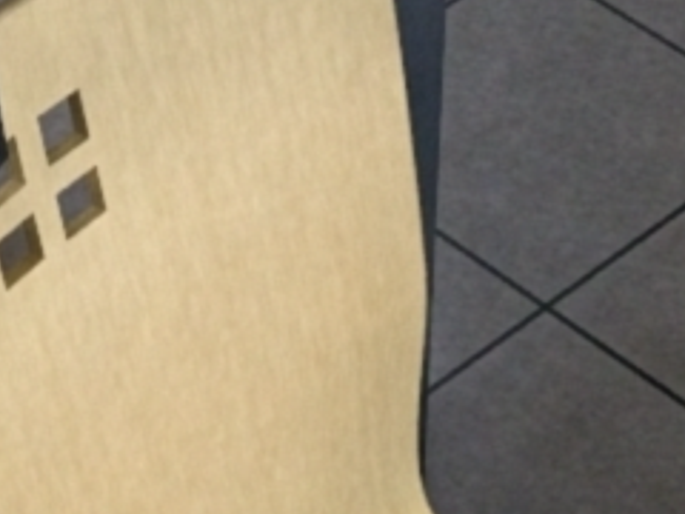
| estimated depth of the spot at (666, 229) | 239 cm |
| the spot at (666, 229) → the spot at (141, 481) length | 105 cm |
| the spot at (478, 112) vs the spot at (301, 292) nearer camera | the spot at (301, 292) |
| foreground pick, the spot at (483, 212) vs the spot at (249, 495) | the spot at (249, 495) |
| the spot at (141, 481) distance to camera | 140 cm |
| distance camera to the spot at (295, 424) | 147 cm |
